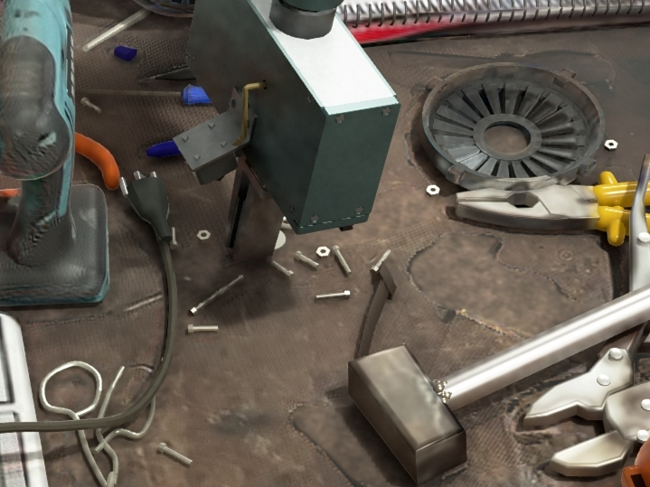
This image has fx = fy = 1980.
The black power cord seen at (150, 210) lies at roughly 115.1 cm from the camera.
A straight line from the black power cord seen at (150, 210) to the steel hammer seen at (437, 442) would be 24.1 cm long.
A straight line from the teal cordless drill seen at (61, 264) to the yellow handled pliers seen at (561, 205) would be 29.3 cm long.
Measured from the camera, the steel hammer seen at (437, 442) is 101.8 cm away.
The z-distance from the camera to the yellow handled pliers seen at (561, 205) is 115.8 cm.
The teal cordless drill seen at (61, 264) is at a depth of 110.4 cm.
